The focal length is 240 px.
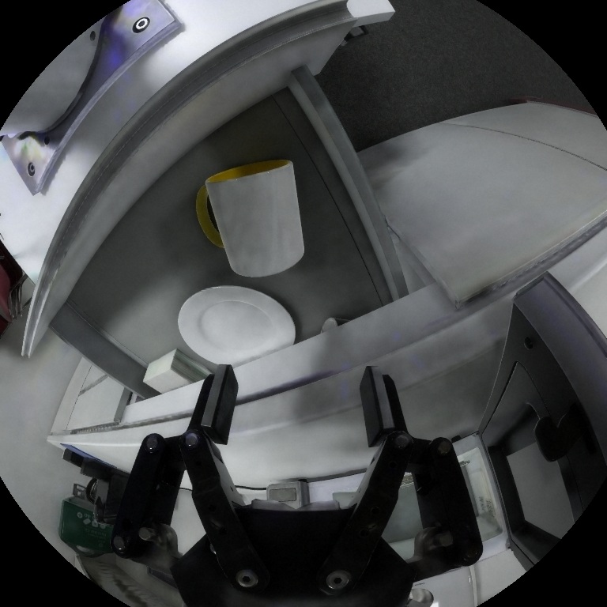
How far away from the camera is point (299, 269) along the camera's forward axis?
317 mm

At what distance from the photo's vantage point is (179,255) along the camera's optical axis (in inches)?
11.29

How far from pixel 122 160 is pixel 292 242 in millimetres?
159

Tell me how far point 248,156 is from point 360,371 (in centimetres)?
23.6

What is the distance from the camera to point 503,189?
9.17 inches

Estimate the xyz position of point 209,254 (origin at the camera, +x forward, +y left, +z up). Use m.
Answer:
(0.291, 0.122, 0.063)

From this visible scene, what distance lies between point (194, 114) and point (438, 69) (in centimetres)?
110.8

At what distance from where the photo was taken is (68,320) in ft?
0.995

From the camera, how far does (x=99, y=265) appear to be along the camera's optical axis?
0.905ft

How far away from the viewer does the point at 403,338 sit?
8.24 inches

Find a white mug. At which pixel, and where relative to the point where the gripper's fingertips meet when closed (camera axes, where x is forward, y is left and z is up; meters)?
[250,197], offset (0.045, 0.039, 0.118)

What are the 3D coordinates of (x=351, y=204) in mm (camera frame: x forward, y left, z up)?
(261, -56, 116)

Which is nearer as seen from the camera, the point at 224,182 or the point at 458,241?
the point at 224,182

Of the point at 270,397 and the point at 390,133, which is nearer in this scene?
the point at 270,397

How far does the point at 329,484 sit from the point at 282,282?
387mm

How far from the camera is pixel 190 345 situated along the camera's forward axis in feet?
1.228

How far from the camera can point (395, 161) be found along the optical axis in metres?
0.472

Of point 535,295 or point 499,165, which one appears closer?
point 535,295
